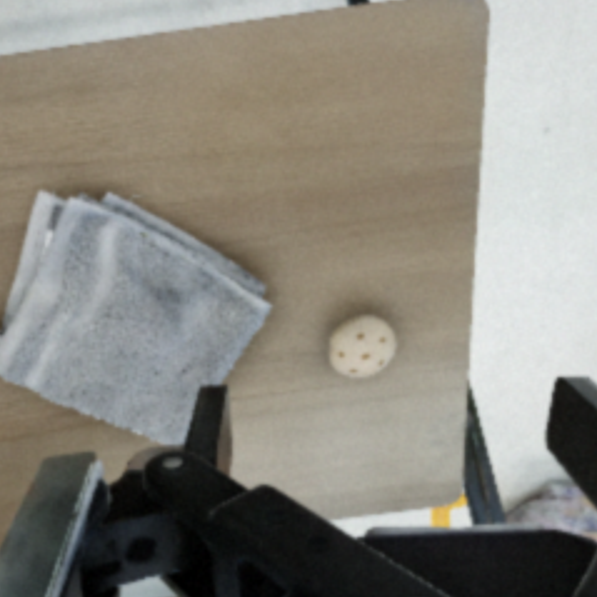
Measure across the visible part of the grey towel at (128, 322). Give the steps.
Actual span ≈ 17.9 cm
Endpoints: (17, 265), (226, 373)
Apparent span = √((226 - 17)² + (373 - 265)²) = 235 px
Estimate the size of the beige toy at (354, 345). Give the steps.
Actual span ≈ 5.2 cm
Endpoints: (329, 345), (394, 345)
Apparent span = 394 - 329 = 65 px
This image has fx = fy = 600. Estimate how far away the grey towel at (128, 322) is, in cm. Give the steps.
Distance from the camera = focal length · actual span / apparent span = 600 · 17.9 / 235 = 45.7 cm
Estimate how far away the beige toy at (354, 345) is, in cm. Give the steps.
Distance from the camera = focal length · actual span / apparent span = 600 · 5.2 / 65 = 48.0 cm
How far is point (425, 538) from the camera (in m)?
0.10
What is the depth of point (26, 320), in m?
0.46
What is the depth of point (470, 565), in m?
0.09
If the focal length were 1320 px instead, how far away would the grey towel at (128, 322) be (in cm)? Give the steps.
Distance from the camera = focal length · actual span / apparent span = 1320 · 17.9 / 235 = 100.5 cm
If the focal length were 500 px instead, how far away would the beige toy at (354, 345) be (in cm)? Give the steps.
Distance from the camera = focal length · actual span / apparent span = 500 · 5.2 / 65 = 40.0 cm
